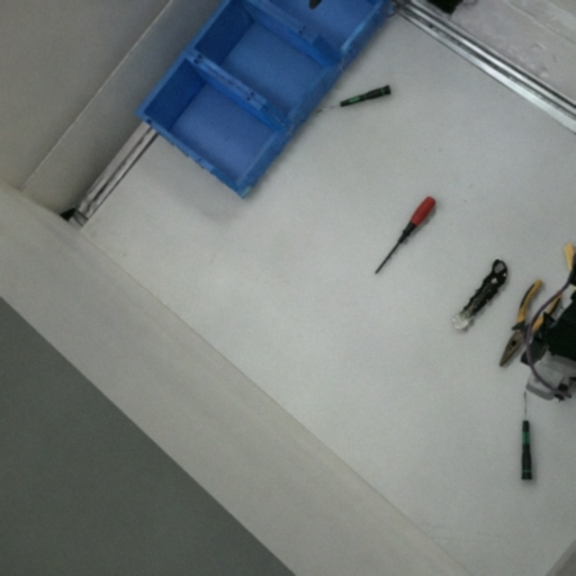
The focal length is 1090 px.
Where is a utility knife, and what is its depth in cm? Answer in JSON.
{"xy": [493, 278], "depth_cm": 188.8}
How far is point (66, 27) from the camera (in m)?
1.88
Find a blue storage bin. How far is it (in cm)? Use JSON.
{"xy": [241, 135], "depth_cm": 210.1}
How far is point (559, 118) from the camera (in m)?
1.94
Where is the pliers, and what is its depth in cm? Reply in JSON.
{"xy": [518, 334], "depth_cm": 184.9}
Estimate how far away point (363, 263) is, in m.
1.97
